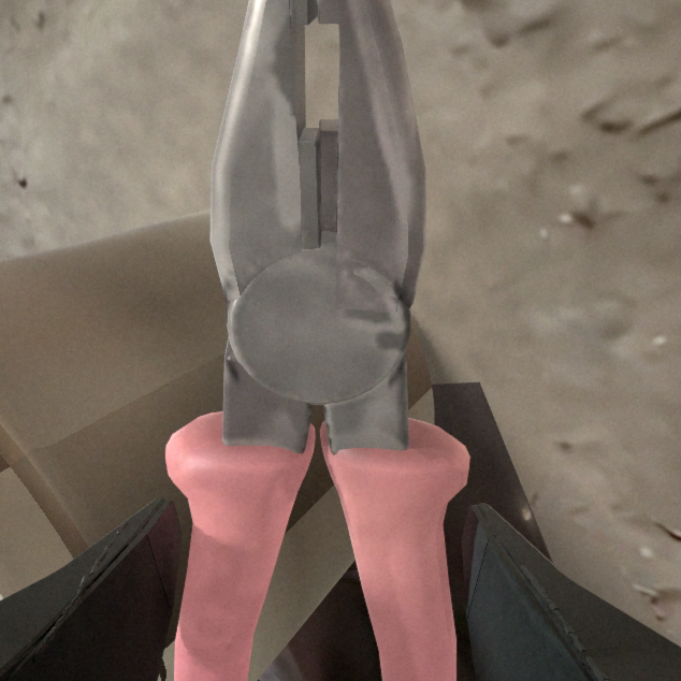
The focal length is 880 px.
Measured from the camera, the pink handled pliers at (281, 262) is 11.4 centimetres away.
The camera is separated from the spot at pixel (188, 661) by 14.4 centimetres.
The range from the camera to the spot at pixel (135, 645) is 12.1 centimetres.
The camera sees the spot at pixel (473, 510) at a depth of 14.0 centimetres.
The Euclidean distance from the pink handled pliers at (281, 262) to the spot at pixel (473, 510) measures 5.3 centimetres.
